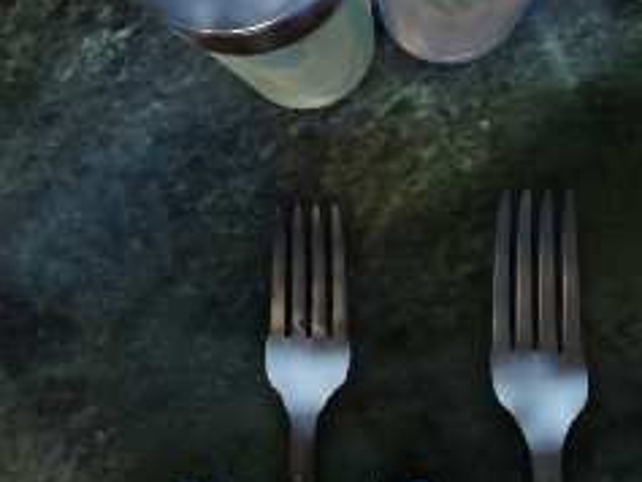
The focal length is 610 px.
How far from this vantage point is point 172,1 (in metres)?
0.099

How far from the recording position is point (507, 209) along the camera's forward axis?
17.5 cm

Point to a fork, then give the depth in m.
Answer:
(551,372), 0.181 m

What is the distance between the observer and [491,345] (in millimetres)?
184

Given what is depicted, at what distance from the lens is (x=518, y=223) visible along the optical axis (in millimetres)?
177

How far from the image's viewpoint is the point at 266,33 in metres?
0.100

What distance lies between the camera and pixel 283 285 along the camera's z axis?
0.188 meters

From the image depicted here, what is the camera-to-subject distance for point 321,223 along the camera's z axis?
181 millimetres

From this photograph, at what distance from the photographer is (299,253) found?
18.5 cm

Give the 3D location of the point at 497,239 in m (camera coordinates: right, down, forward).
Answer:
(0.050, -0.002, 0.178)

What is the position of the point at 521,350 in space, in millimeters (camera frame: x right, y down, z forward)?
(56, 29, 182)
